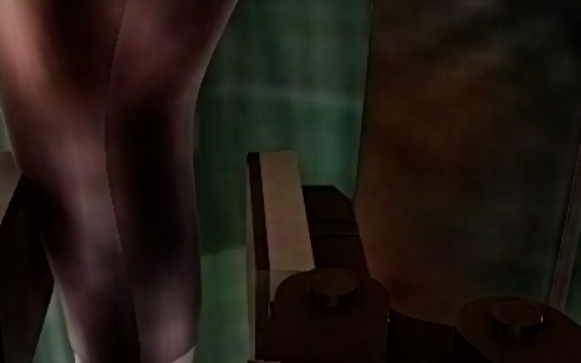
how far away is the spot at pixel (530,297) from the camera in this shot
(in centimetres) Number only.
27.6
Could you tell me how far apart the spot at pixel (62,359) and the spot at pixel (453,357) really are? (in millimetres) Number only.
188
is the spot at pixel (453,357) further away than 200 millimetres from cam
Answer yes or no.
No.
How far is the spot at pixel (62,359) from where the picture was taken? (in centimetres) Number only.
28.9
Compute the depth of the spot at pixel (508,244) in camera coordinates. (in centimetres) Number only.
27.4
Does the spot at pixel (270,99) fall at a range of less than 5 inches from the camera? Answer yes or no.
No.
